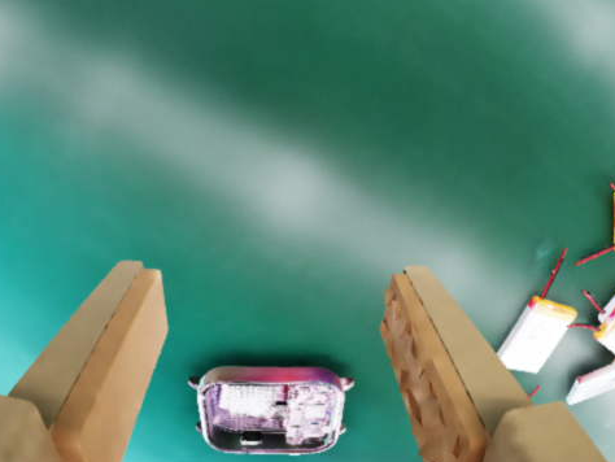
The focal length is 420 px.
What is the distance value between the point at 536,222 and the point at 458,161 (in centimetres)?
3.4

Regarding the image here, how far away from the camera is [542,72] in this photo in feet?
0.312

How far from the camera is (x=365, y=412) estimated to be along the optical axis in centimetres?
13.7

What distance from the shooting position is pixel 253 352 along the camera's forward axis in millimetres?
123

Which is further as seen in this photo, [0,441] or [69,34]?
[69,34]

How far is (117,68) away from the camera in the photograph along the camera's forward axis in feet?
0.289

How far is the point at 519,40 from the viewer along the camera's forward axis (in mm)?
92

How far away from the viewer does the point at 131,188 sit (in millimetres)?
100

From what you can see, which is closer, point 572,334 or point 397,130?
point 397,130

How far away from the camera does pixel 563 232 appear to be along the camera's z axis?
115mm

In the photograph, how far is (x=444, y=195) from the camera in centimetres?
10.7

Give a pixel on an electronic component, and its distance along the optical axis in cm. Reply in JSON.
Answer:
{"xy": [260, 421], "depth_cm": 13.2}

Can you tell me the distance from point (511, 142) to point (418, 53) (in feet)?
0.115

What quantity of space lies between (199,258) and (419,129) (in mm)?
66

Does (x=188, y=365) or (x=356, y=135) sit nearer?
(x=356, y=135)

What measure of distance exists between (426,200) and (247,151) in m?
0.048

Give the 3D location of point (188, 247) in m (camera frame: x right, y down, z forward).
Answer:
(-0.031, 0.004, 0.108)

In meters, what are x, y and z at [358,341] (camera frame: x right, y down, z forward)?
(0.016, 0.033, 0.124)
